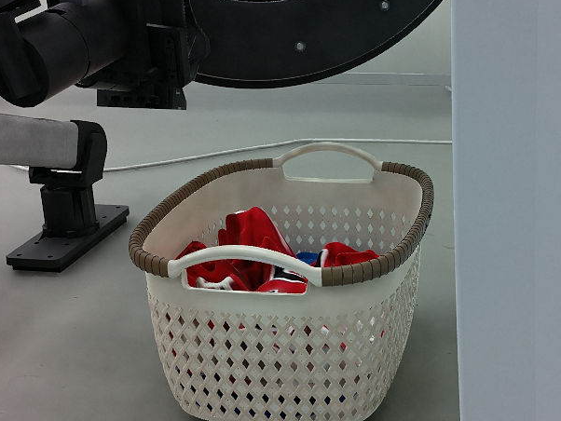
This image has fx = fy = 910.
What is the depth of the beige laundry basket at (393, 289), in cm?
74.5
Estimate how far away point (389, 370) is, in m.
0.741
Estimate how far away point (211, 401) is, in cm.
72.8
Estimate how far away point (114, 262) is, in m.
1.096
